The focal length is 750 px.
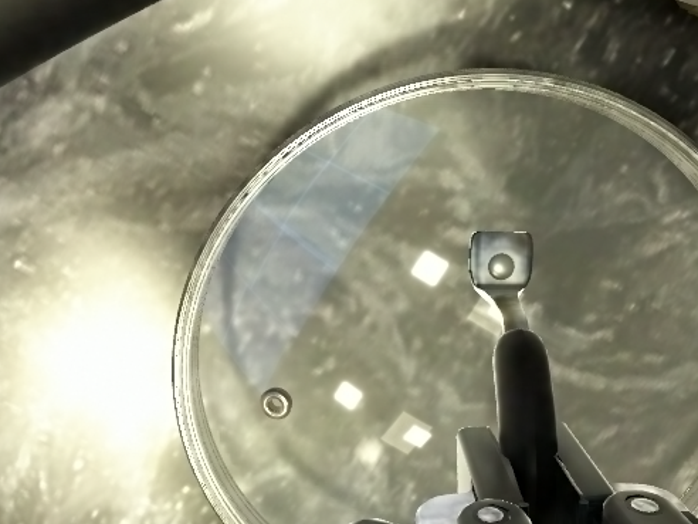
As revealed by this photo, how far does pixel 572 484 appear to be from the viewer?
134 mm

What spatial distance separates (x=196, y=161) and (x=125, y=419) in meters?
0.087

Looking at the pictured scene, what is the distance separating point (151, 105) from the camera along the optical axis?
21.4 cm

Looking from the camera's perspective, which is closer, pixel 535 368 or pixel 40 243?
pixel 535 368

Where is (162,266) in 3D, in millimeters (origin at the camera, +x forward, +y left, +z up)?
(227, 56, -1)

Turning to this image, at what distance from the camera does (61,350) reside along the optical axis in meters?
0.235

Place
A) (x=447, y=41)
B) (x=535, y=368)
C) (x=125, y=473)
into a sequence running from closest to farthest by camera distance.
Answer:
(x=535, y=368) → (x=447, y=41) → (x=125, y=473)

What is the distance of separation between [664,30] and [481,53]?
0.051 metres

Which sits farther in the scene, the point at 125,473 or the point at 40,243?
the point at 125,473

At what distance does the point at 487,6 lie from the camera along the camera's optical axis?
206mm

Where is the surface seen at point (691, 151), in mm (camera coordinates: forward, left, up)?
(187, -85, 28)

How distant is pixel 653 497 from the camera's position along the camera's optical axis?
0.123m

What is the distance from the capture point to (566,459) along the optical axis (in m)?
0.144

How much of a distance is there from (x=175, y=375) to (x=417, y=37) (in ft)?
0.371

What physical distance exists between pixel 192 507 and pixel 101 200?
0.106 meters

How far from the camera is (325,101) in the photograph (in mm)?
214

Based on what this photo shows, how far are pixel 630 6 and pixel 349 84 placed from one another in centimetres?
8.0

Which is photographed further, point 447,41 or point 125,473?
point 125,473

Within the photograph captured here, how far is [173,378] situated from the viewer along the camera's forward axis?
0.203 meters

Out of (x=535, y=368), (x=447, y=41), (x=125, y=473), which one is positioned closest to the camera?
(x=535, y=368)

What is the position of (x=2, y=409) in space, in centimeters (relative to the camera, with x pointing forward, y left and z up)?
(24.1, 11.0, -4.7)

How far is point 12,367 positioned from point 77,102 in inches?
3.37

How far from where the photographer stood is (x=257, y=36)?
0.209m
